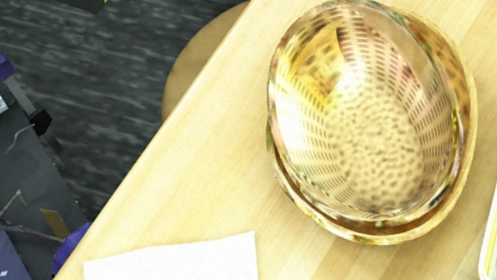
How far does the brown wicker basket at 349,158 lie from the point of view of this shot? Reply in plain English.
Answer: I'd estimate 910 mm.
I'm wondering whether the brown wicker basket at 349,158 is less wide than 300 mm. (Y/N)
Answer: Y
